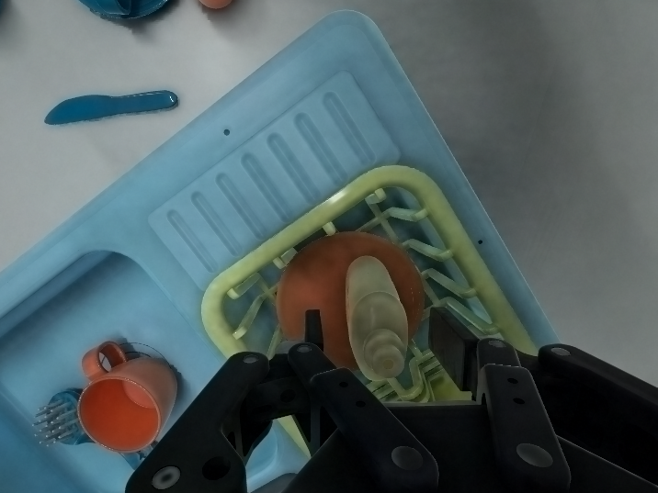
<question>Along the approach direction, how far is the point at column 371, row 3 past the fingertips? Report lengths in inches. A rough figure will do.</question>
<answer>5 inches.</answer>
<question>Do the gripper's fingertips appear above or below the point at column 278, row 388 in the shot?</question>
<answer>Above.</answer>
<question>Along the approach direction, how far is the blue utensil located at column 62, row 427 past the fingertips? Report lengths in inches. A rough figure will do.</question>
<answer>2 inches.</answer>
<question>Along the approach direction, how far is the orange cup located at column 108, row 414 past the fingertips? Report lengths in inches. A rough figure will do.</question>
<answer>2 inches.</answer>
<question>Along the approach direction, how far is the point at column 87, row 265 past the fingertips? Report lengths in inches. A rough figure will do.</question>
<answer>2 inches.</answer>
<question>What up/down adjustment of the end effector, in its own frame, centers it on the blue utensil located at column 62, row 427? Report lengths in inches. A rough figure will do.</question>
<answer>Down by 4 inches.</answer>
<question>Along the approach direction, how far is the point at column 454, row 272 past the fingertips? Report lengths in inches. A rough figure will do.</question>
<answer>2 inches.</answer>
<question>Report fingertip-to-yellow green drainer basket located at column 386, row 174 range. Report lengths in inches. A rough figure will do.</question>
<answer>3 inches.</answer>
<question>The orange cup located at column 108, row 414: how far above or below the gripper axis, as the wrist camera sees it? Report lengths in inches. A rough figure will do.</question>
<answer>Down by 4 inches.</answer>
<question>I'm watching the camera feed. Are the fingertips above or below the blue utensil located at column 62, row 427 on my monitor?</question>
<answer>Above.</answer>
